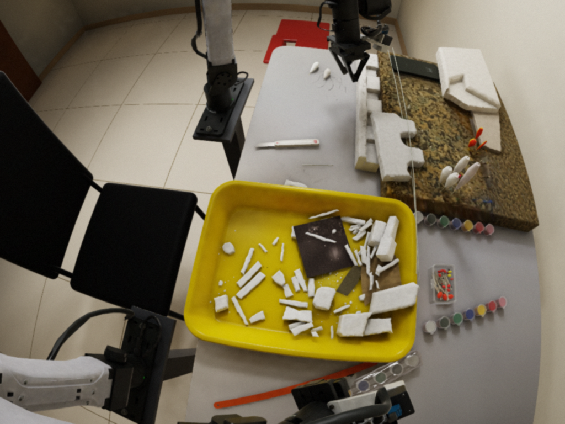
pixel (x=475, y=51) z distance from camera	71 centimetres
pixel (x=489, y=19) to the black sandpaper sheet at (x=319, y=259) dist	121 centimetres
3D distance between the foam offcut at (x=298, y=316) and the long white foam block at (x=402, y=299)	18 centimetres
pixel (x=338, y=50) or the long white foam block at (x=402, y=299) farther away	Pixel (x=338, y=50)
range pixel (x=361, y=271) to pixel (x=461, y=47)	130 centimetres
